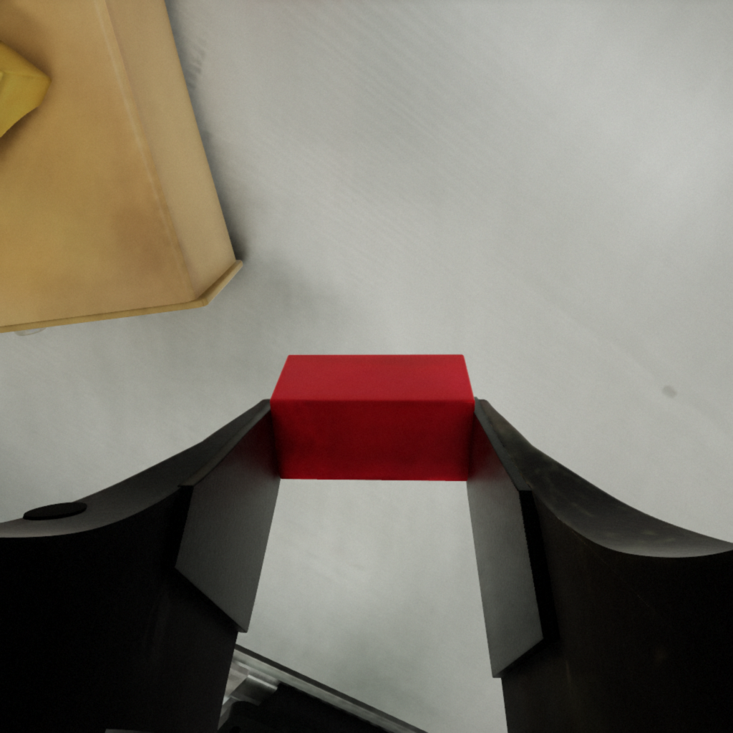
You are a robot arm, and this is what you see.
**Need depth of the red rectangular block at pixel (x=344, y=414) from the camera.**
0.132 m

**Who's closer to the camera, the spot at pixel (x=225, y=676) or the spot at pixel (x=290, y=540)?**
The spot at pixel (x=225, y=676)

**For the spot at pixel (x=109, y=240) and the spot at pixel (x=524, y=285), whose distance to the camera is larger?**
The spot at pixel (x=524, y=285)

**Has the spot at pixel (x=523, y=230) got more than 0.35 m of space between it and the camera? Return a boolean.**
False

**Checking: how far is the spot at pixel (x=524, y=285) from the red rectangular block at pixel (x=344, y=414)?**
0.159 m

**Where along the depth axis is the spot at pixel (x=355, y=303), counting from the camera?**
0.265 m

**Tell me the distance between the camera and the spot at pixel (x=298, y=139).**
0.234 m

